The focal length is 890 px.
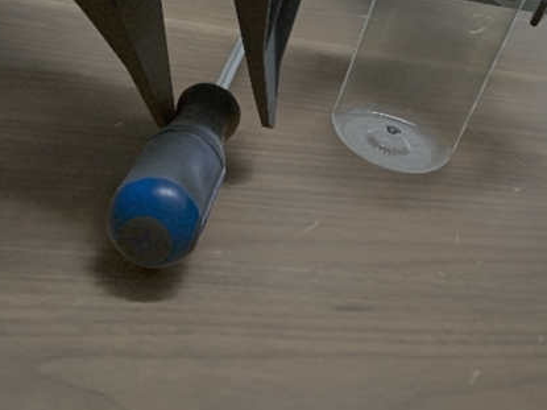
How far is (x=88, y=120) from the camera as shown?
38.3 cm

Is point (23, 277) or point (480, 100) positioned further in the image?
point (480, 100)

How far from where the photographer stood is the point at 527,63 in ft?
1.887

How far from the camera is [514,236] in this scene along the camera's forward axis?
40.2 cm

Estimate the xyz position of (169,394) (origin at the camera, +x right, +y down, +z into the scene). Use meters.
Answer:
(-0.032, 0.058, 0.274)

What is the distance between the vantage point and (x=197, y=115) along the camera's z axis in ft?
1.170

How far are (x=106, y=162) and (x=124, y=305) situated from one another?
0.083m

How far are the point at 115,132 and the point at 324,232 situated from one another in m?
0.101

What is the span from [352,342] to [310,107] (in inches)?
6.46

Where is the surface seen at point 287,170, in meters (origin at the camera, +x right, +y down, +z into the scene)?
(0.006, -0.015, 0.395)

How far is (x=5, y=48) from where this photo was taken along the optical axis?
413 millimetres

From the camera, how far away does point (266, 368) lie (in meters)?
0.294

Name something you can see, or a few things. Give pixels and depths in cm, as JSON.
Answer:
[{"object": "screwdriver", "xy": [170, 193], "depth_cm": 29.6}]

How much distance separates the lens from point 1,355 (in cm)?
26.8

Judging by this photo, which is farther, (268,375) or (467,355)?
(467,355)

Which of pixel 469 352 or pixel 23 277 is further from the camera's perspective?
pixel 469 352

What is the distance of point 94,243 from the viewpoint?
320 mm

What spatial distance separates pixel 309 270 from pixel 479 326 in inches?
2.69
